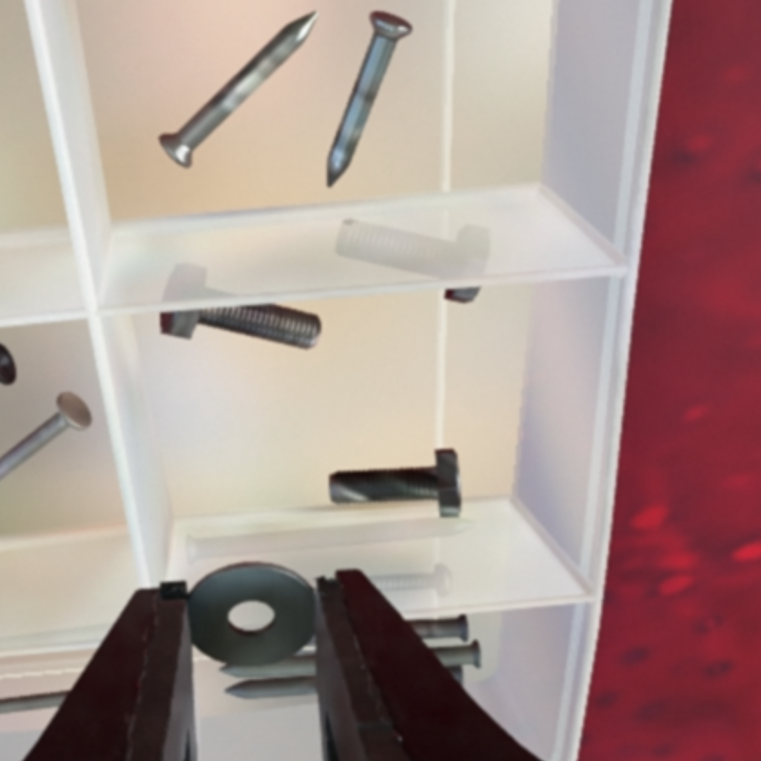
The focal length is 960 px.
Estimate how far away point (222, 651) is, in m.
0.10
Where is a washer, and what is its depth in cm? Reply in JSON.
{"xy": [286, 638], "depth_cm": 9.9}
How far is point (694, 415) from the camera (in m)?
0.15
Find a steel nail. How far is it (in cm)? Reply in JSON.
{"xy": [364, 86], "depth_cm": 11.7}
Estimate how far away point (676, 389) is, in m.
0.15
